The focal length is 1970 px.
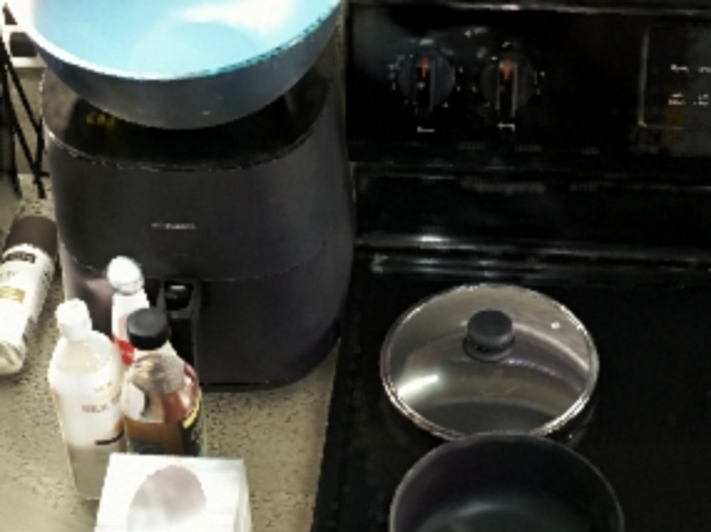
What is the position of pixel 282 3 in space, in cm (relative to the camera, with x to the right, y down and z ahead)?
(-6.5, -23.3, 175.2)

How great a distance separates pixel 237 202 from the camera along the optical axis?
5.537 ft

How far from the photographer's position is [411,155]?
1.812 meters

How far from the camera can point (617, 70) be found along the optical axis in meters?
1.736

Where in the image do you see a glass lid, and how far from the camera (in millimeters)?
[523, 384], 1733 millimeters

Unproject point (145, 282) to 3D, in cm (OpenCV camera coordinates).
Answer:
(-18.6, 1.4, 176.0)

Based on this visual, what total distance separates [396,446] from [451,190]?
0.862ft

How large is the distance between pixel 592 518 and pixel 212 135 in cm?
45.3

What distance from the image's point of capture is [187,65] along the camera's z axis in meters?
1.735

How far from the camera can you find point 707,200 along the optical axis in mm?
1831

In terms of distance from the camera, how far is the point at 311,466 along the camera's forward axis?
179.5 cm

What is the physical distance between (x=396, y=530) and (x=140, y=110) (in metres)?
0.396

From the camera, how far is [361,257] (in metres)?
1.899

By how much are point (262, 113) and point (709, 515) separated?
0.513 m

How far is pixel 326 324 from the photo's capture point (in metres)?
1.834
